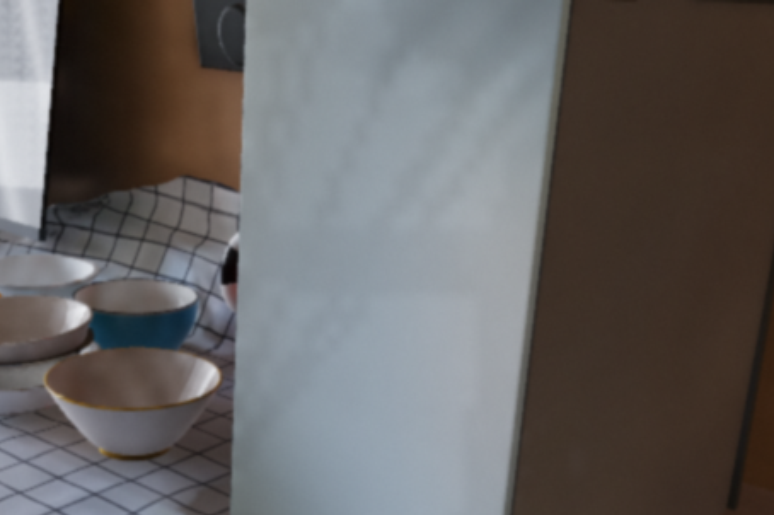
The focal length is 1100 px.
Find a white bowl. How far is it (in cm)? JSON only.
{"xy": [154, 403], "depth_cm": 102.9}
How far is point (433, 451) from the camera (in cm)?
61.1
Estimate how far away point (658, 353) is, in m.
0.691
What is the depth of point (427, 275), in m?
0.591
